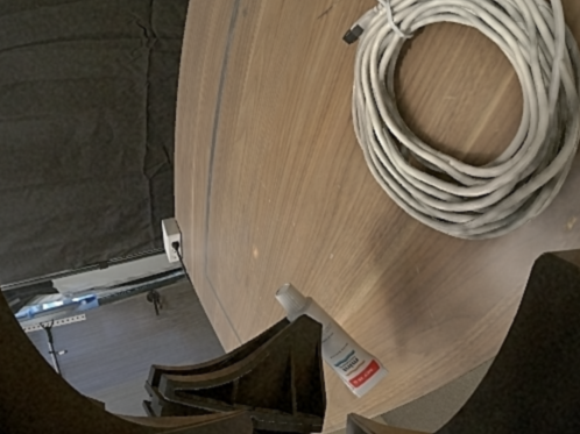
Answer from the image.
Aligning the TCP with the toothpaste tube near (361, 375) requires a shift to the right.
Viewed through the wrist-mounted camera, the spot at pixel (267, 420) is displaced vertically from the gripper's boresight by 42 mm down.
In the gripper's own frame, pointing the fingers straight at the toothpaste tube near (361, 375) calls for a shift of 41 mm right and 78 mm down.
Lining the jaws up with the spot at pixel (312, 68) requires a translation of 0 mm right and 174 mm up.
